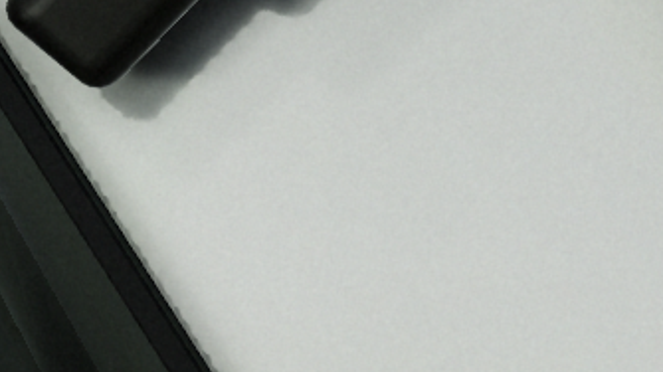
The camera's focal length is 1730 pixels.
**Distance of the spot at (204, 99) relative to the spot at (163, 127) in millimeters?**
5

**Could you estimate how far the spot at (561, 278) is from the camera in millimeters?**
179

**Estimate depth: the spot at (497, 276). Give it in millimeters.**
179

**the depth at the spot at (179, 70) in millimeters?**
180

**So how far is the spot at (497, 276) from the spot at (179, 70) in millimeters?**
39

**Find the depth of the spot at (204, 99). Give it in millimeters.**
180

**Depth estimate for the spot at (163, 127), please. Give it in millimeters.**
179

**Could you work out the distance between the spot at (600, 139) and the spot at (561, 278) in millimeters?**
15

